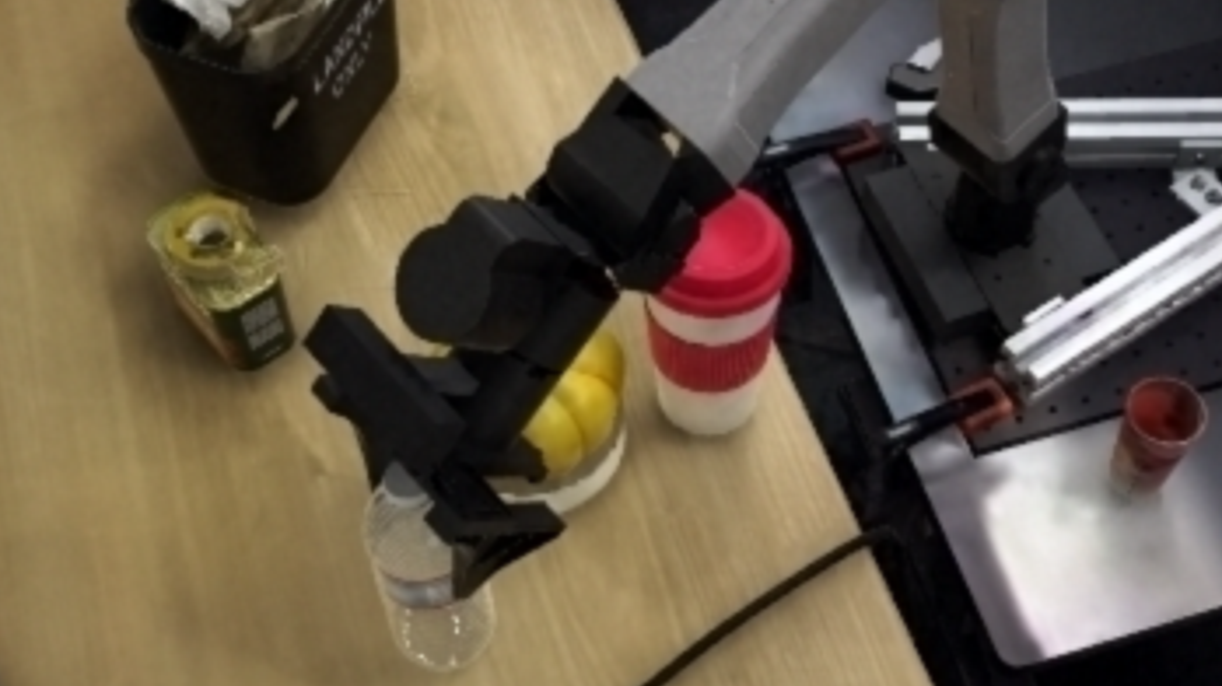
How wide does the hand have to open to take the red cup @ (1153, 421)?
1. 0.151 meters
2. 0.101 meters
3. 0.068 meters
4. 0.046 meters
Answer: 4
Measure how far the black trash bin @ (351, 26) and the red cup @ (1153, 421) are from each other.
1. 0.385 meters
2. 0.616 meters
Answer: 2
